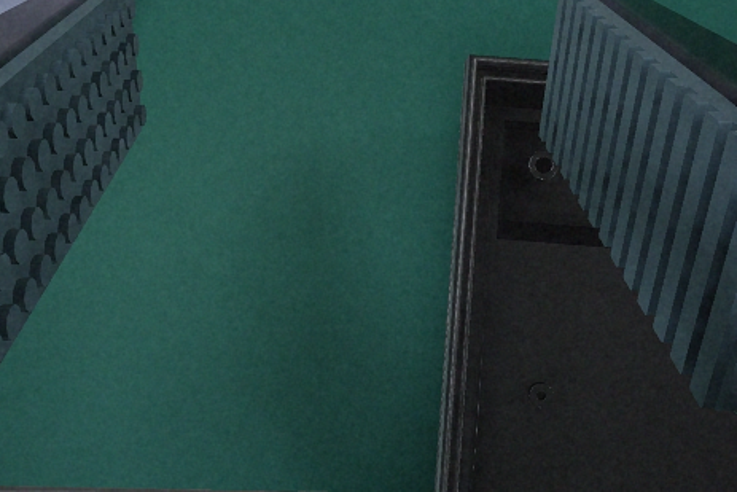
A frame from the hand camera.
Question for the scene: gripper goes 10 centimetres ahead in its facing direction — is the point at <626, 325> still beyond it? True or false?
false

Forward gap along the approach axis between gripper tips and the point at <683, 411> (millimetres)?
34 millimetres

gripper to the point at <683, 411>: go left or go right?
right

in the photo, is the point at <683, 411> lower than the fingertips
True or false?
true

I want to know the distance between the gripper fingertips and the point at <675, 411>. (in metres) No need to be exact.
0.13 metres

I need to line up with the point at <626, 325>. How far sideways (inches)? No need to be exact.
right by 3 inches

